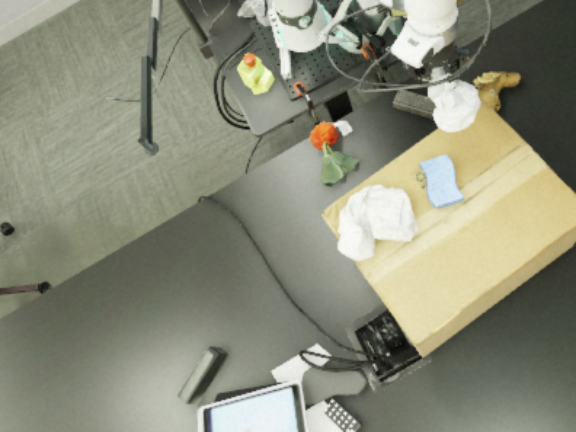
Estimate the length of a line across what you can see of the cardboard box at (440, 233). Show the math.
True size ≈ 46.2 cm
Edges: (371, 285), (541, 158)
Size in the image = √((541 − 371)² + (285 − 158)²) = 212 px
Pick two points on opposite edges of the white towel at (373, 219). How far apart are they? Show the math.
True size ≈ 16.5 cm
Edges: (340, 234), (410, 204)
Size in the image = √((410 − 340)² + (234 − 204)²) = 76 px
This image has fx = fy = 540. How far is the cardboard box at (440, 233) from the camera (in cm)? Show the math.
Distance from the camera = focal length × true size ÷ size in the image = 540 × 46.2 ÷ 212 = 117.7 cm
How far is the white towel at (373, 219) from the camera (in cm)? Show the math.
Distance from the camera = focal length × true size ÷ size in the image = 540 × 16.5 ÷ 76 = 117.2 cm
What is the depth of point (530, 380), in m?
1.252
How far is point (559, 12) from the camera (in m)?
1.625
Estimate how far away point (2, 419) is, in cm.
148.0
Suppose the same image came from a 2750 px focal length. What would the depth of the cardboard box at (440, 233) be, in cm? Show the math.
Distance from the camera = focal length × true size ÷ size in the image = 2750 × 46.2 ÷ 212 = 599.3 cm
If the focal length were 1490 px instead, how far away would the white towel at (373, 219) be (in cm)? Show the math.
Distance from the camera = focal length × true size ÷ size in the image = 1490 × 16.5 ÷ 76 = 323.5 cm
